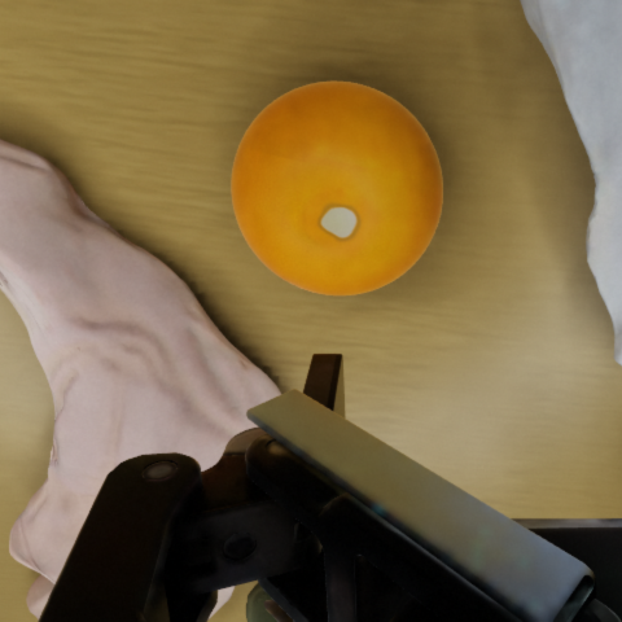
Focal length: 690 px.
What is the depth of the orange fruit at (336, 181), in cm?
22.6
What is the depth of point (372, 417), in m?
0.316
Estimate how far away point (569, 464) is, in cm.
32.3
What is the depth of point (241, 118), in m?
0.265
